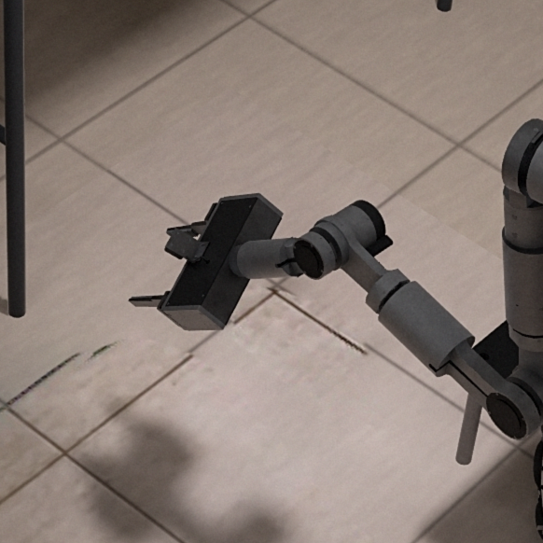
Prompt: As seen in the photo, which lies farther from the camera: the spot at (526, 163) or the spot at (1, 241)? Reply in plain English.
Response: The spot at (1, 241) is more distant.

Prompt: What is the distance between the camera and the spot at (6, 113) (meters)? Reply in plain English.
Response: It's 2.83 m away.

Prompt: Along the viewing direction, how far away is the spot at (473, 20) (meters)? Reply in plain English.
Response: That's 3.62 m.

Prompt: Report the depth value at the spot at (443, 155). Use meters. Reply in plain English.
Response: 3.39 m from the camera.

